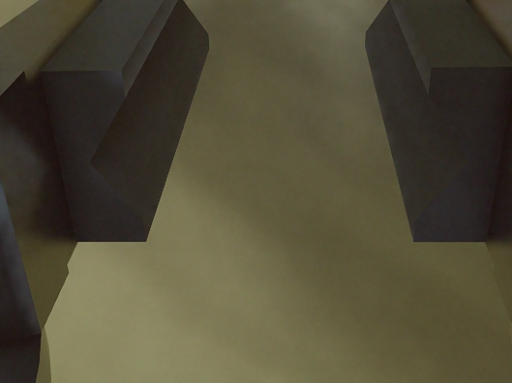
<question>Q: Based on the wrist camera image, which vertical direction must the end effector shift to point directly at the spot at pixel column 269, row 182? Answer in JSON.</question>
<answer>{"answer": "down"}</answer>
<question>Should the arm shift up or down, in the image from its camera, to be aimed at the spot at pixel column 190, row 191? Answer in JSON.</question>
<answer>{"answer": "down"}</answer>
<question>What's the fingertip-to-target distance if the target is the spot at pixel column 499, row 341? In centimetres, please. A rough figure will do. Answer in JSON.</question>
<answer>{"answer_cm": 11}</answer>
